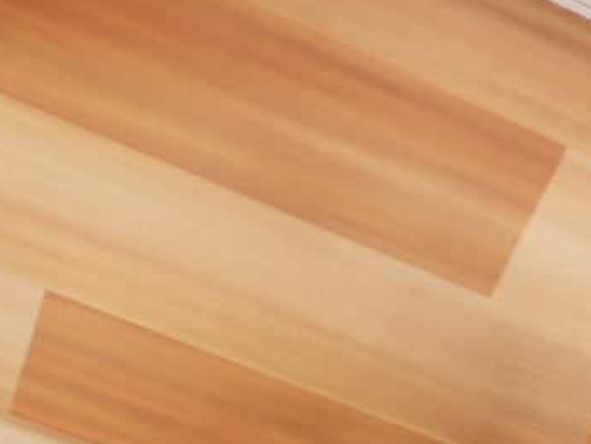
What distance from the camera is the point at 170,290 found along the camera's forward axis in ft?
0.458

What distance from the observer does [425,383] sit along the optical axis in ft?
0.453

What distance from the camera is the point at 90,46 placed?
130 millimetres

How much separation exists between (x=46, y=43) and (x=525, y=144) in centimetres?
8.1

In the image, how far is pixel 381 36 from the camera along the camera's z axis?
124mm

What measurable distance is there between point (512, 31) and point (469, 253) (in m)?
0.038

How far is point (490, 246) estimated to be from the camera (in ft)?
0.427

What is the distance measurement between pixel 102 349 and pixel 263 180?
45mm

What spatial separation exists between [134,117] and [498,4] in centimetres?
6.3

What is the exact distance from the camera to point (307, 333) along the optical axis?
138 mm

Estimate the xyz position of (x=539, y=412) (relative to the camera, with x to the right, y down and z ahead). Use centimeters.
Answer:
(4.6, 3.6, 13.7)

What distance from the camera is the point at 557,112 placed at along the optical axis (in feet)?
0.403

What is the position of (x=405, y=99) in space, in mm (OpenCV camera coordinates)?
(18, -20, 126)

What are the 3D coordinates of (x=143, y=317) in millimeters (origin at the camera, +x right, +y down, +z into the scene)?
(-28, 18, 141)

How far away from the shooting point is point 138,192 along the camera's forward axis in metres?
0.135

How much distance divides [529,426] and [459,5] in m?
0.078

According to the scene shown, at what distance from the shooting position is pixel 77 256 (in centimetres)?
14.0

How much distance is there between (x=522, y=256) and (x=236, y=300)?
52 millimetres
